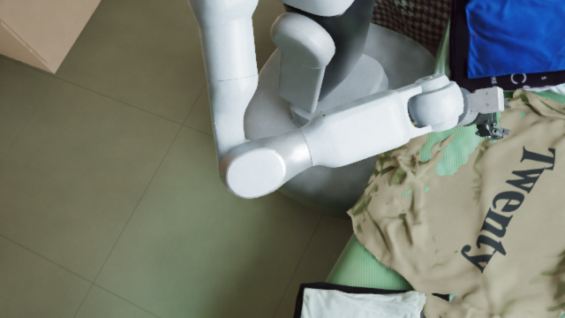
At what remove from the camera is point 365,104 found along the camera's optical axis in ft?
4.028

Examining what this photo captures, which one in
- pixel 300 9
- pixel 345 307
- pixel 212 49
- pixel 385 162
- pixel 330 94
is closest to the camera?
pixel 212 49

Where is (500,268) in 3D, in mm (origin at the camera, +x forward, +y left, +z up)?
(1521, -464, -234)

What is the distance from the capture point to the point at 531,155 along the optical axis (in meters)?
1.612

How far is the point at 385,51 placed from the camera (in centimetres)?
203.9

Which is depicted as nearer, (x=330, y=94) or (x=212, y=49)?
(x=212, y=49)

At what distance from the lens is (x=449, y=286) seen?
1535 mm

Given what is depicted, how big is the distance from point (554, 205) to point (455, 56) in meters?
0.427

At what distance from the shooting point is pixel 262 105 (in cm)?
207.8

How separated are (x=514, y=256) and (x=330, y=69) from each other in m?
0.582

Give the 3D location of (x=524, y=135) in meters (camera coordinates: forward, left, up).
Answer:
(1.632, -0.553, 0.053)

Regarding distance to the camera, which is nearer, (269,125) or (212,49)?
(212,49)

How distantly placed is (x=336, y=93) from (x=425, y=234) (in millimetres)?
509

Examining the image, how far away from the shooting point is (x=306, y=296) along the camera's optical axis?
1.600m

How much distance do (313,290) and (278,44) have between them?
21.58 inches

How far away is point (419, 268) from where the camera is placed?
1.577 meters

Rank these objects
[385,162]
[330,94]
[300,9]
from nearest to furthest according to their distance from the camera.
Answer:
[300,9] → [385,162] → [330,94]

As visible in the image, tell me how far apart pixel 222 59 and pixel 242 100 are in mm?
76

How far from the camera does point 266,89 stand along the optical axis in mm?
2097

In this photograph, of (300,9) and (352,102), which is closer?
(352,102)

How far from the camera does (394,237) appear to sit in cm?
162.1

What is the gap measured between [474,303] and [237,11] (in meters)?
0.797

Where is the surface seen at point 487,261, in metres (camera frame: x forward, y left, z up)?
(1.530, -0.439, -0.218)
